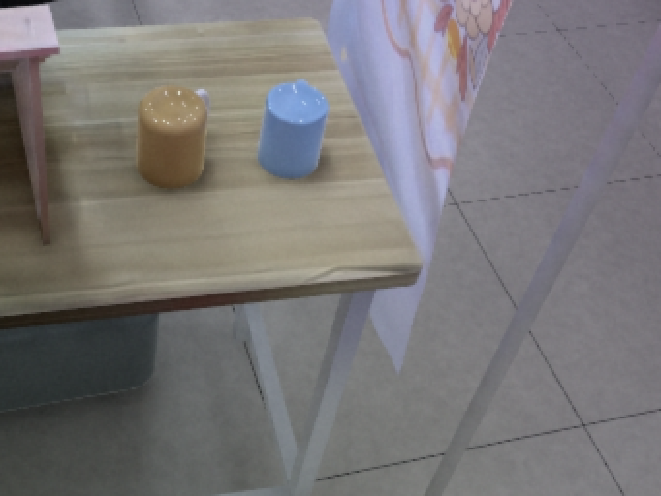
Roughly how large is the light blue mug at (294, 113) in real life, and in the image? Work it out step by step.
Actual size ~ 12.8 cm
Opposite edges: (282, 177), (302, 79)
Size in pixels = sqrt((302 - 282)**2 + (177 - 79)**2) = 100 px
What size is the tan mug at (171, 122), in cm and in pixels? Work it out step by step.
Actual size ~ 12.3 cm
Opposite edges: (164, 187), (176, 87)
Size in pixels = sqrt((176 - 164)**2 + (187 - 87)**2) = 101 px
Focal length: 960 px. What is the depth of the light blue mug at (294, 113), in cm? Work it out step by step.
Distance = focal length * actual size / size in pixels = 960 * 12.8 / 100 = 122.9 cm
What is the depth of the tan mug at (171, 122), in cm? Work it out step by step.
Distance = focal length * actual size / size in pixels = 960 * 12.3 / 101 = 116.9 cm
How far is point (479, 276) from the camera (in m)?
2.111
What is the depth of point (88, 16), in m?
2.655
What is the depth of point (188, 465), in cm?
173.6
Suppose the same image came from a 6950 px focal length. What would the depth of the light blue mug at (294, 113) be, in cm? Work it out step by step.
Distance = focal length * actual size / size in pixels = 6950 * 12.8 / 100 = 889.6 cm
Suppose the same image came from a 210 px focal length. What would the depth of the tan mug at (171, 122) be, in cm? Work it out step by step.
Distance = focal length * actual size / size in pixels = 210 * 12.3 / 101 = 25.6 cm
